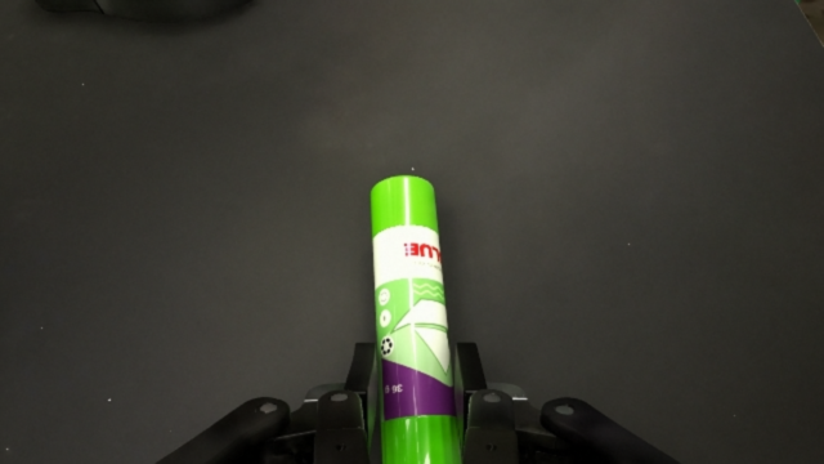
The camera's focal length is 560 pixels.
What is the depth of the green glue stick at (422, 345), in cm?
19.4
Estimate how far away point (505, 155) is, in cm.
27.2
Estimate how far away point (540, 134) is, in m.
0.28
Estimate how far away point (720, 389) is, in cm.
22.6
